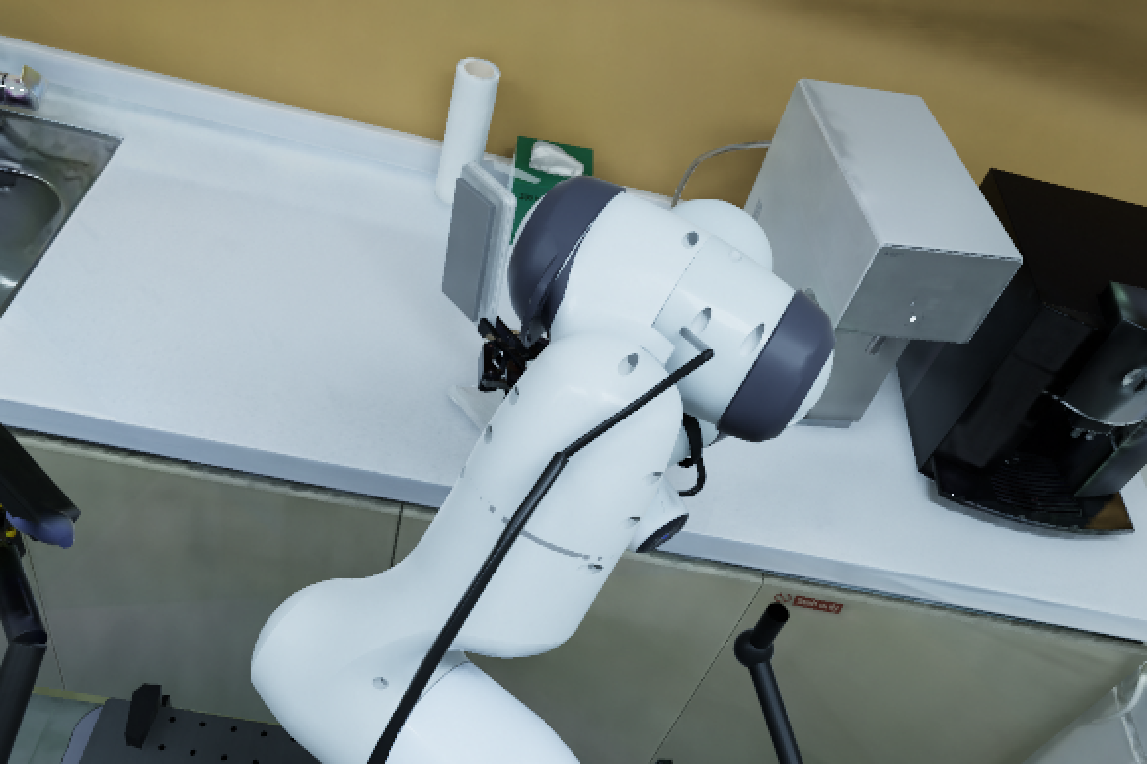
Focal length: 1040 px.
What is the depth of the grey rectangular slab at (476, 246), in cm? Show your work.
Real size: about 17.3 cm
Edges: (465, 315), (489, 173)
Size in pixels = sqrt((489 - 465)^2 + (315 - 173)^2) = 144 px
Depth = focal length * real size / size in pixels = 1040 * 17.3 / 144 = 124.9 cm
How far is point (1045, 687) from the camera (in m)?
1.51
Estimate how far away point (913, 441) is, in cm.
146.4
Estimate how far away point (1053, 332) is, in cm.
122.1
